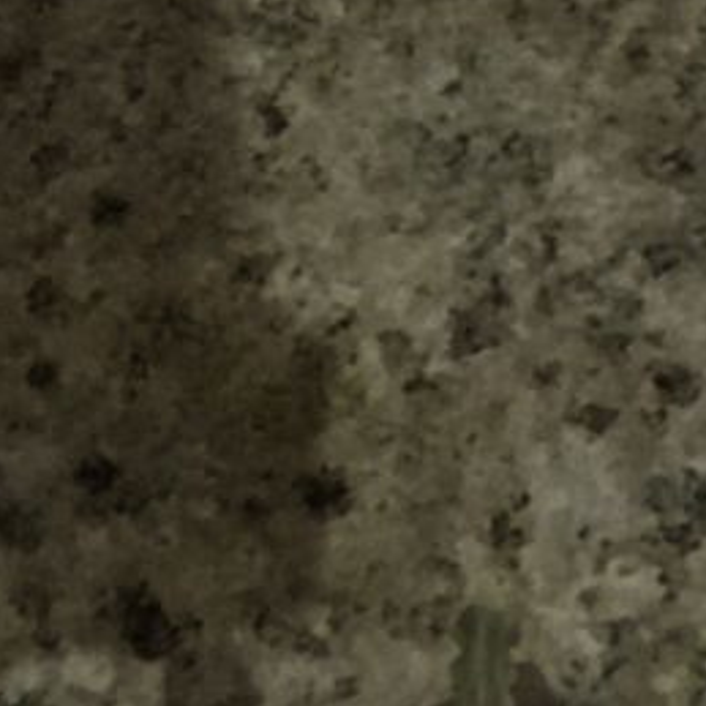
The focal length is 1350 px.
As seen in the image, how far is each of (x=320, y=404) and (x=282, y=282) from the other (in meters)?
0.02

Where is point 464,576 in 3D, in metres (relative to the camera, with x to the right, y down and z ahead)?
(0.018, 0.036, 0.217)

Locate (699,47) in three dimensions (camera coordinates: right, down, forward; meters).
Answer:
(0.065, -0.056, 0.263)

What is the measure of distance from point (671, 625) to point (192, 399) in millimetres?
88

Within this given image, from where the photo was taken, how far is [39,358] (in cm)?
23.4

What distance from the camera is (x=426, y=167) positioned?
252mm

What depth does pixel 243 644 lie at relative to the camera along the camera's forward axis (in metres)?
0.21

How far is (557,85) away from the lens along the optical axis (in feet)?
0.85

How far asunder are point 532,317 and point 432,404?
0.02m

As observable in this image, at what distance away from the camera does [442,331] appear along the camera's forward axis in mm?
237

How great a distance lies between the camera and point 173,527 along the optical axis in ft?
0.72

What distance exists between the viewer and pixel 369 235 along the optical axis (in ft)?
0.81

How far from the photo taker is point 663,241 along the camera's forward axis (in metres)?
0.24

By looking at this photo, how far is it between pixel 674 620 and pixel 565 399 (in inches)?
1.65

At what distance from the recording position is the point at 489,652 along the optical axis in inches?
5.69

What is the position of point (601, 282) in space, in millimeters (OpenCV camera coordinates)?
(43, -12, 241)
